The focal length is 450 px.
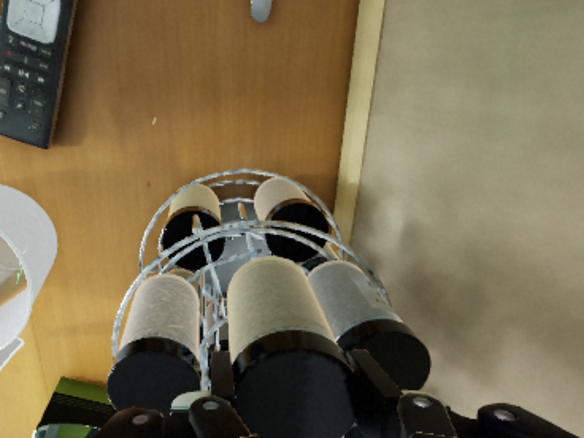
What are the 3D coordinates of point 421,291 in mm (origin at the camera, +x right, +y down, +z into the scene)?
(77, 47, 294)

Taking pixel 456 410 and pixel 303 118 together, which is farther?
pixel 303 118

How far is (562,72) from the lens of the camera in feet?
0.672

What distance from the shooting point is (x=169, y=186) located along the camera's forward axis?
1.310 ft

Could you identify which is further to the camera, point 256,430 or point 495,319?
point 495,319

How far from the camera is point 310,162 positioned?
41.9 centimetres

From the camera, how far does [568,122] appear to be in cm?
20.0

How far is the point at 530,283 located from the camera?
213 mm

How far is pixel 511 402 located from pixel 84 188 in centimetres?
35.0

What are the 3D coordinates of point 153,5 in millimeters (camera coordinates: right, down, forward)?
(-110, -163, 357)

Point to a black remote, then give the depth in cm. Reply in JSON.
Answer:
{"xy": [35, 96], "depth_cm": 33.1}

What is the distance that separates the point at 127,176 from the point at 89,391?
0.777 ft

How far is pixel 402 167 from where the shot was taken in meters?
0.321

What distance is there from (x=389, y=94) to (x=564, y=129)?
6.01 inches

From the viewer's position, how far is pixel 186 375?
195 millimetres

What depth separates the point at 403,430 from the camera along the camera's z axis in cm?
11.2

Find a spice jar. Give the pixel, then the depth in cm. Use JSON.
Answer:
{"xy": [161, 295], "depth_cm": 24.1}

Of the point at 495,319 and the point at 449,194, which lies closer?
the point at 495,319

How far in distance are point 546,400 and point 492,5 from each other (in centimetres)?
18.0

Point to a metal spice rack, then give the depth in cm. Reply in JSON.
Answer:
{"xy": [235, 218], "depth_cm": 41.3}
